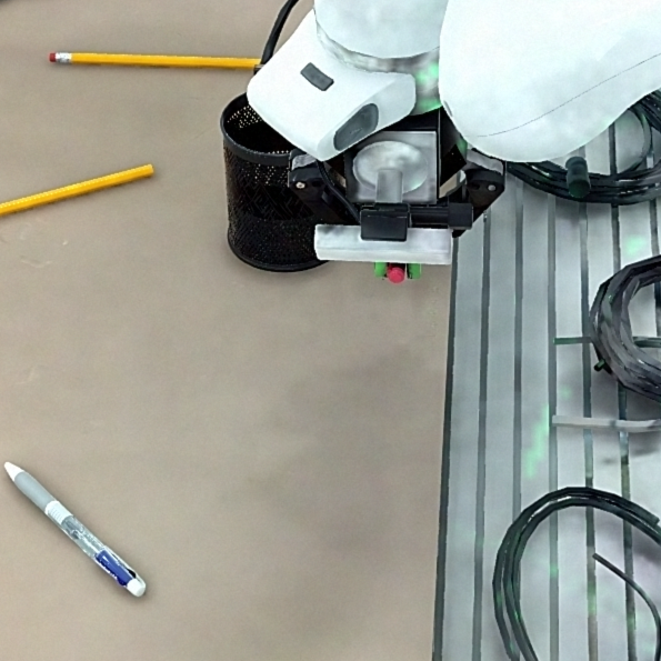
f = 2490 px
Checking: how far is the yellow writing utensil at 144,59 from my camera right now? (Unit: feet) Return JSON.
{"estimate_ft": 6.2}
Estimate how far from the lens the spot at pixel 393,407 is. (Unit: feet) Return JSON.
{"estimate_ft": 5.2}
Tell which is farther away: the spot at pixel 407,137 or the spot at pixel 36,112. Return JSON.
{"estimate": "spot at pixel 36,112"}
